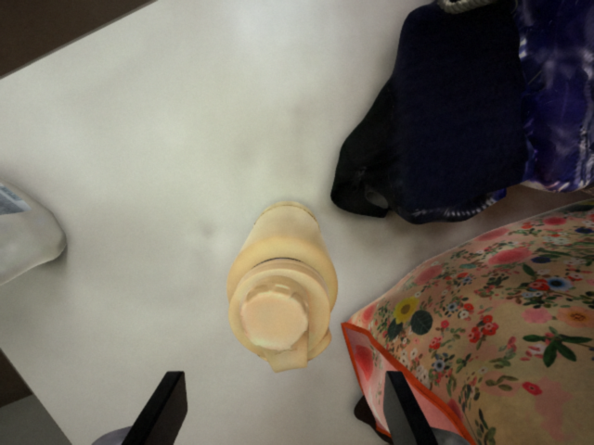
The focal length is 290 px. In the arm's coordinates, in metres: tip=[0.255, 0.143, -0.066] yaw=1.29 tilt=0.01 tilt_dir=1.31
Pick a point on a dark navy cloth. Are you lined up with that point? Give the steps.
Dark navy cloth: pixel (454, 118)
Going straight down, the gripper lands at: (287, 329)
Gap right in the picture ≈ 0.169 m
Gap up in the picture ≈ 0.138 m
Picture right, in the arm's axes = (cos(yaw), sin(yaw)) = (cos(1.29), sin(1.29)) = (0.277, 0.961)
Picture up, in the arm's axes = (-sin(yaw), cos(yaw)) = (-0.961, 0.277)
Move = gap right × picture right + gap up × picture up = 0.169 × (0.277, 0.961) + 0.138 × (-0.961, 0.277) = (-0.086, 0.201) m
Goal = tip + move = (0.255, 0.143) + (-0.086, 0.201) = (0.169, 0.344) m
Length of the move = √((-0.086)² + 0.201²) = 0.219 m
Lined up (within 0.02 m)? 0.219 ≥ 0.02, so no
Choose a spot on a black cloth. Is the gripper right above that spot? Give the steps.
Black cloth: pixel (370, 144)
Going straight down, the gripper lands at: (287, 329)
Gap right in the picture ≈ 0.101 m
Gap up in the picture ≈ 0.115 m
Picture right, in the arm's axes = (cos(yaw), sin(yaw)) = (cos(1.29), sin(1.29)) = (0.277, 0.961)
Picture up, in the arm's axes = (-sin(yaw), cos(yaw)) = (-0.961, 0.277)
Move = gap right × picture right + gap up × picture up = 0.101 × (0.277, 0.961) + 0.115 × (-0.961, 0.277) = (-0.083, 0.129) m
Goal = tip + move = (0.255, 0.143) + (-0.083, 0.129) = (0.172, 0.272) m
Length of the move = √((-0.083)² + 0.129²) = 0.153 m
Lined up (within 0.02 m)? 0.153 ≥ 0.02, so no
